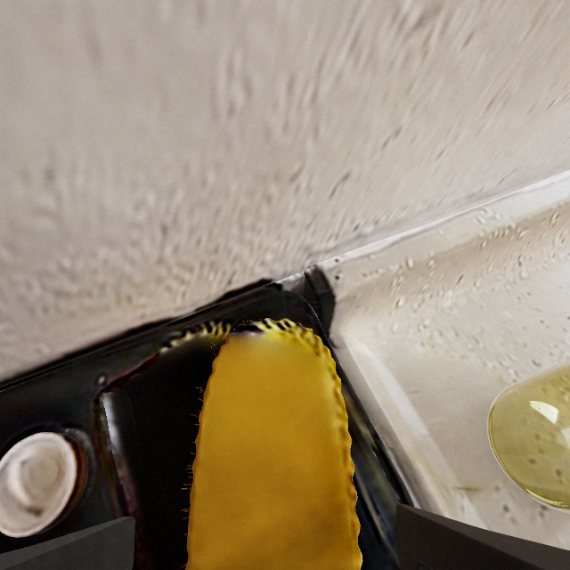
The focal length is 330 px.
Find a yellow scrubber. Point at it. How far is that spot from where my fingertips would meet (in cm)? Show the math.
Where the fingertips would meet: pixel (266, 534), depth ≈ 9.5 cm
Yellow scrubber: pixel (297, 476), depth ≈ 11.5 cm
Ahead = object depth - fingertip depth = 11.5 - 9.5 = 2.0 cm
Right of the fingertips ≈ 1.0 cm
Down from the fingertips ≈ -0.5 cm
Total distance = √(ahead² + right² + down²) = √(2.0² + 1.0² + (-0.5)²) = 2.3 cm
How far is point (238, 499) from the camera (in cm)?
11.1
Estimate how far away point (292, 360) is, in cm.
13.5
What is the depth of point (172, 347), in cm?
15.8
